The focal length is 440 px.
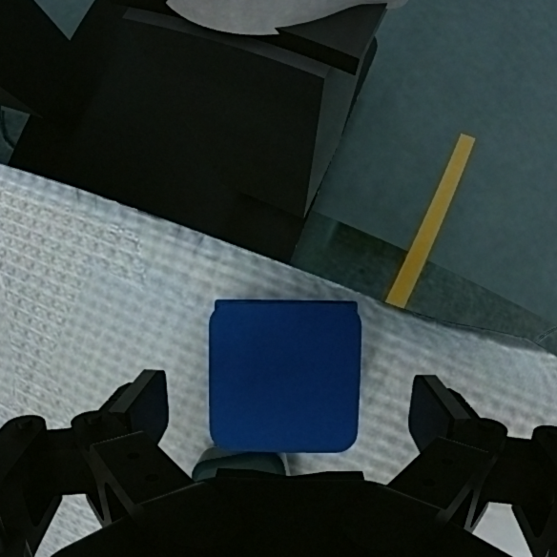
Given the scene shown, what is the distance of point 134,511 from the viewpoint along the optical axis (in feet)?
0.21

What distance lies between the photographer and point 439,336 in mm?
228

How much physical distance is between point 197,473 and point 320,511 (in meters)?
0.15

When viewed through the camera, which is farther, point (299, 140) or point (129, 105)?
point (129, 105)

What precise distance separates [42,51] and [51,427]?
25.47 inches

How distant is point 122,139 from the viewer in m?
0.83

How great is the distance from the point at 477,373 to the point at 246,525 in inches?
7.75

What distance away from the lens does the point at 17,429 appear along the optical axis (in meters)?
0.09

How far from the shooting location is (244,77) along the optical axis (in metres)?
0.28

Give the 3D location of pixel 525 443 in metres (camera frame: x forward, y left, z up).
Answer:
(0.099, -0.066, -0.042)

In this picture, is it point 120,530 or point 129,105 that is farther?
point 129,105

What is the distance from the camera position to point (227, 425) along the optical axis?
0.556 ft

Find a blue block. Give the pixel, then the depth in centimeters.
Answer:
(277, 366), 17.0 centimeters

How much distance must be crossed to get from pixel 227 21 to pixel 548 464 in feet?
0.82

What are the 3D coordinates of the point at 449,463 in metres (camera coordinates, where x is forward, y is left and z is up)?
(0.078, -0.034, -0.036)

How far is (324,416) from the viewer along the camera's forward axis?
169mm

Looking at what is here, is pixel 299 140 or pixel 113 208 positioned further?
pixel 299 140

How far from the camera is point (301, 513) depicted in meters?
0.07
